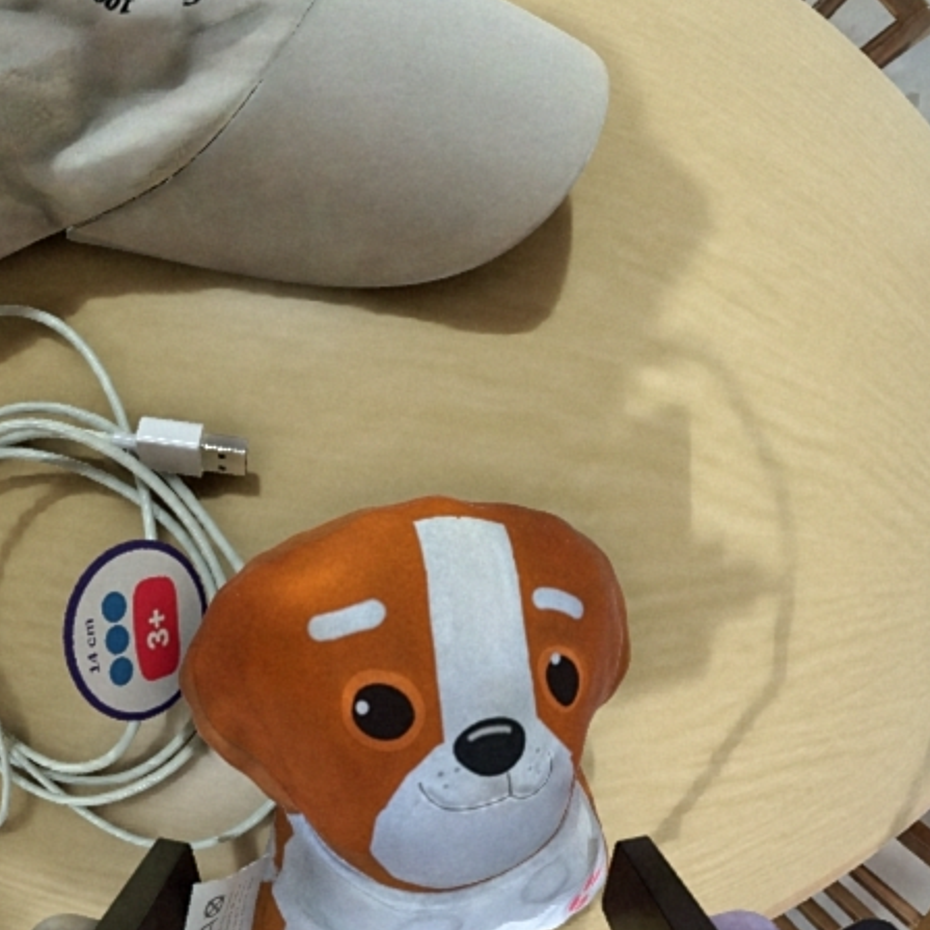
<question>Quick sanity check: is the white charging cable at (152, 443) closer than 260 mm to the end effector tips? True or false?</question>
<answer>true</answer>
<question>Work out how far the gripper fingertips are from the surface at (748, 831). Give it in millimetres.</question>
<answer>194 mm</answer>
<question>what's the forward distance to the surface at (219, 874) from the fingertips along the tool axis
Give it in millimetres.</question>
<answer>34 mm</answer>
<question>Which direction and how far sideways to align the fingertips with the surface at (219, 874), in millimetres?</question>
<answer>left: 61 mm</answer>
